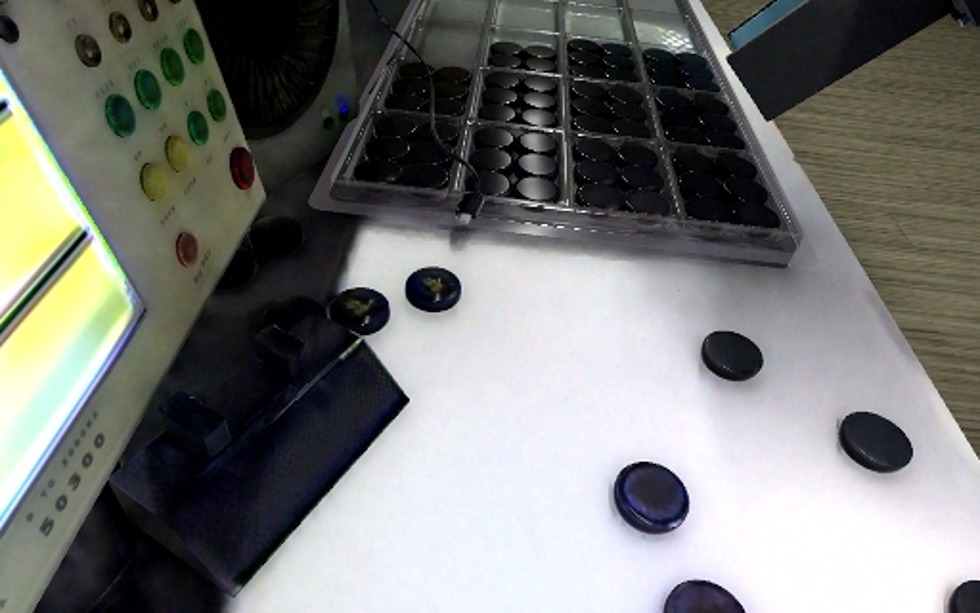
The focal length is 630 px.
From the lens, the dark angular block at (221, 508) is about 9.0 in away.
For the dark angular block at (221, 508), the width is 2.5 in.
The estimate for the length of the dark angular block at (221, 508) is 4.4 in.
